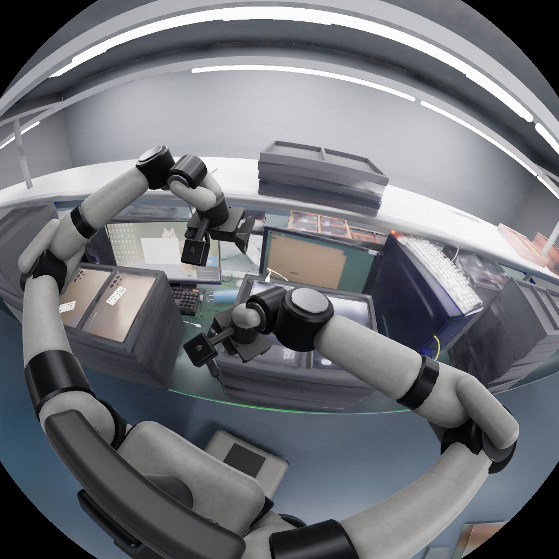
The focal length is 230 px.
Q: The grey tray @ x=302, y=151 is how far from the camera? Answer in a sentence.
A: That's 805 millimetres.
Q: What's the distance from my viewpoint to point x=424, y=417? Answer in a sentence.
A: It's 190 millimetres away.
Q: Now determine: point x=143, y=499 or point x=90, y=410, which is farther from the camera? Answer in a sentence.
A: I think point x=90, y=410.
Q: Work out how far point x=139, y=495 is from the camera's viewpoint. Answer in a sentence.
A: It's about 81 millimetres away.
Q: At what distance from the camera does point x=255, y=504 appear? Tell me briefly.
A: Looks like 171 millimetres.
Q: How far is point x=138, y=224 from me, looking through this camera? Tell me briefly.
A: 808 millimetres, roughly.
